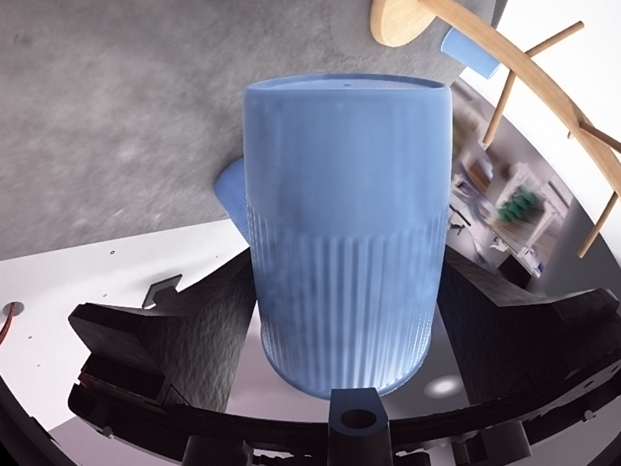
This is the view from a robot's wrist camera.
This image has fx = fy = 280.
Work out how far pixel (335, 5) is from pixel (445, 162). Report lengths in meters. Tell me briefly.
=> roughly 0.200 m
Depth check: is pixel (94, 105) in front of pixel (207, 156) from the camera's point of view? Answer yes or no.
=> Yes.
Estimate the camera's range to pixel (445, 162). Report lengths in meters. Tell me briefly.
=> 0.061 m or so.
